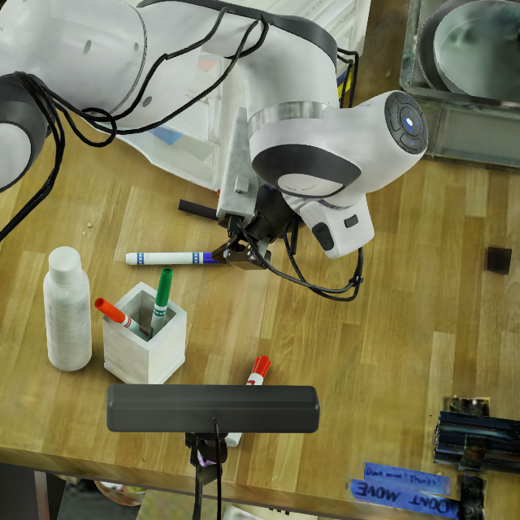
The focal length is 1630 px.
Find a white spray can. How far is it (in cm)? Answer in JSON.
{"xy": [60, 322], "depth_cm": 177.9}
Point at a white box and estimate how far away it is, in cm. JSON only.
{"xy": [136, 351], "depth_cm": 178.4}
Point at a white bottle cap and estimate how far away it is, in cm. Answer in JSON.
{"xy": [68, 264], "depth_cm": 172.2}
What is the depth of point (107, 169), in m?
2.044
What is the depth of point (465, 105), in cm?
199.9
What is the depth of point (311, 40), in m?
1.663
